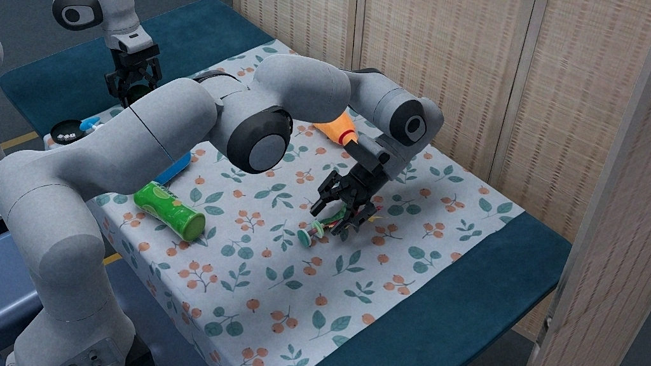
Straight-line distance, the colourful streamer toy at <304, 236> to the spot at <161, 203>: 0.3 m.
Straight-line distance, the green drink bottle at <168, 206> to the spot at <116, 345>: 0.3 m.
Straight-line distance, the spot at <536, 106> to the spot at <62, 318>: 1.2 m.
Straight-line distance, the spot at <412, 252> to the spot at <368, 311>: 0.2 m.
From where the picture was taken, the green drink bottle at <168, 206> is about 1.4 m away.
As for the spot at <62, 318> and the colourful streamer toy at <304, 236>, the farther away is the colourful streamer toy at <304, 236>.
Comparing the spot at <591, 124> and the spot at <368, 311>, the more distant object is the spot at <591, 124>.
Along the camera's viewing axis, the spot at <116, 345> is 1.2 m out.
